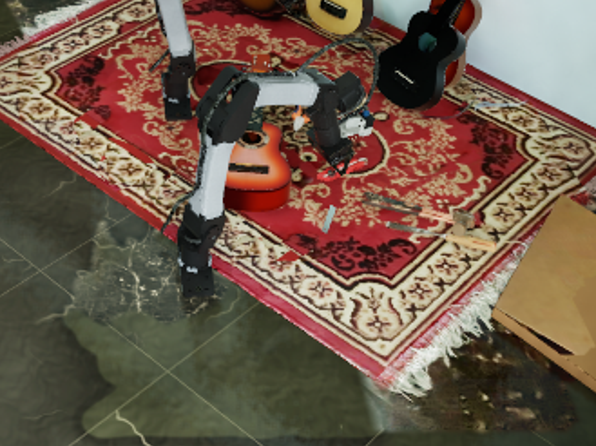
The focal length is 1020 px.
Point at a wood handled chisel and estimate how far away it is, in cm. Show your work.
Location: (470, 240)
Opposite edges: (385, 223), (496, 247)
Size in the image = √((496 − 385)² + (247 − 223)²) = 114 px
Physical size ≈ 25.9 cm
Depth = focal length × physical size / size in the image = 1020 × 25.9 / 114 = 231.7 cm
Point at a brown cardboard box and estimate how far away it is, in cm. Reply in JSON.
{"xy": [595, 319], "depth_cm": 218.8}
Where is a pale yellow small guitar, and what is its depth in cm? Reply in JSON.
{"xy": [346, 2], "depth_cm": 287.7}
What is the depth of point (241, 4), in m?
2.991
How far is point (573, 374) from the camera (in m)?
2.111
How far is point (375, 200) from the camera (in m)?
2.428
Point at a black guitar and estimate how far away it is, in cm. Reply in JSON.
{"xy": [430, 35], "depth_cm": 269.1}
